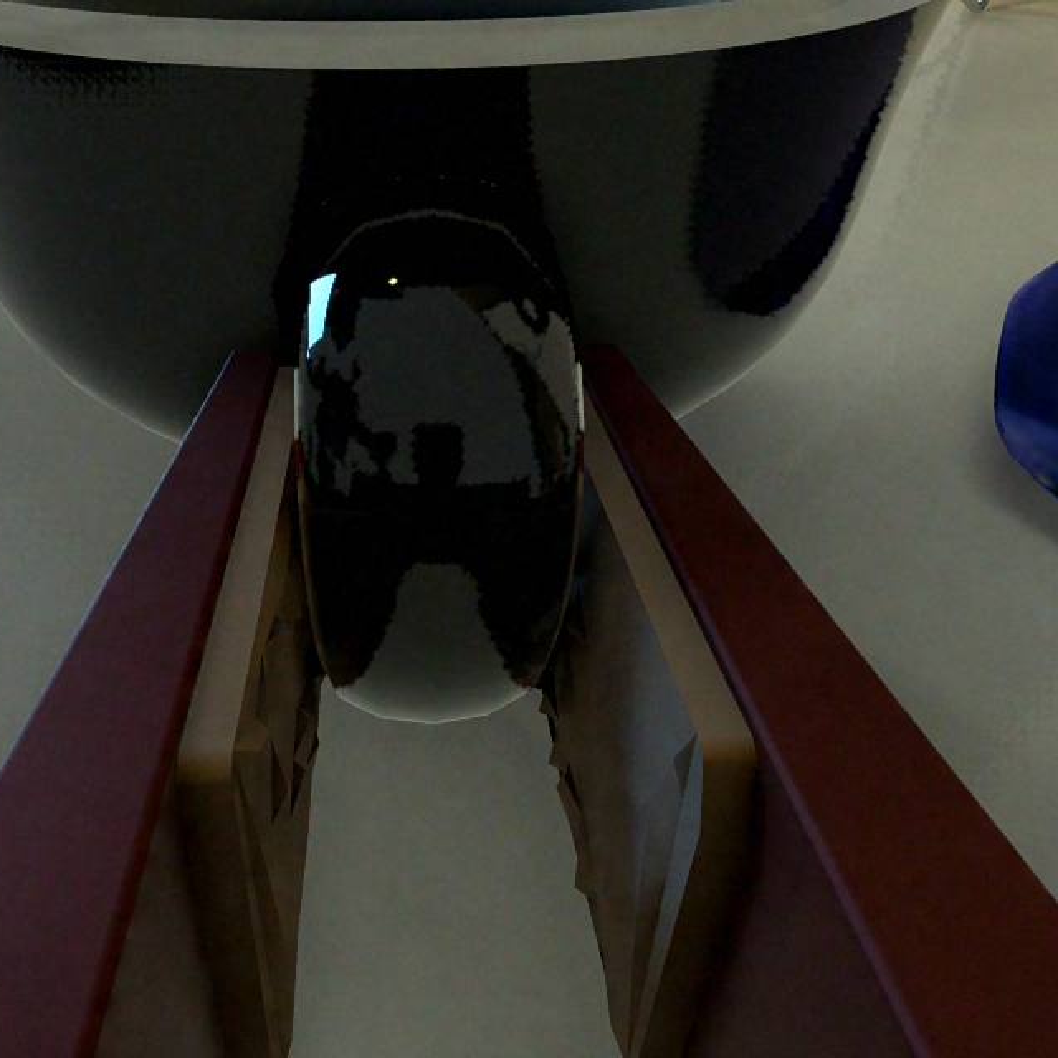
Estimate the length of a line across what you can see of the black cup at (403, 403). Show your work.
Physical size ≈ 4.2 cm
Edge pixels: (403, 21), (403, 720)
Size in pixels = 720 - 21 = 699 px
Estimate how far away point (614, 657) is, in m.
0.043
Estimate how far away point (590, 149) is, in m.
0.060
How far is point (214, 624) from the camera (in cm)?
3.9
